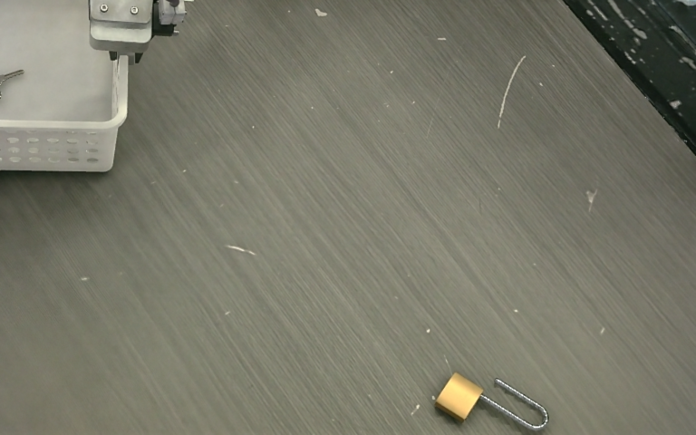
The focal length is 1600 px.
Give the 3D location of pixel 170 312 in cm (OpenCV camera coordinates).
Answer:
(-13.5, 7.2, 122.5)

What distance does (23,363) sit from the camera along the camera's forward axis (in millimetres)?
1192

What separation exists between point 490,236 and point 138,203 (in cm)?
28.3

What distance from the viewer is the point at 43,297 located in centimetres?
121.9

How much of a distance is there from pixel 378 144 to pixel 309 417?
24.9cm

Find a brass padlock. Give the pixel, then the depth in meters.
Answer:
(454, 392), 1.203 meters

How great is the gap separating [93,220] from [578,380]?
39.7 centimetres

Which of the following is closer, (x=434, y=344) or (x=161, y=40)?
(x=434, y=344)

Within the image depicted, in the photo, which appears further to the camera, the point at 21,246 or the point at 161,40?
the point at 161,40

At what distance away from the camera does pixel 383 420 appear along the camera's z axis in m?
1.201

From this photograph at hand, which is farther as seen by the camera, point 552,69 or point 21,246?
point 552,69

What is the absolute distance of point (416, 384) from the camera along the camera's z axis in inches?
47.96

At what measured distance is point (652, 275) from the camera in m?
1.287

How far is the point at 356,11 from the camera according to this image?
4.536ft

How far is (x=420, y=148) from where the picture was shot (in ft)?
4.337

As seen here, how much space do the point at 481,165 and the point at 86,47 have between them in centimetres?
34.1

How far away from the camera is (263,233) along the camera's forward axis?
1267 millimetres

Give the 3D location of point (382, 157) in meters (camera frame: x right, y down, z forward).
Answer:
(0.029, -0.049, 1.314)
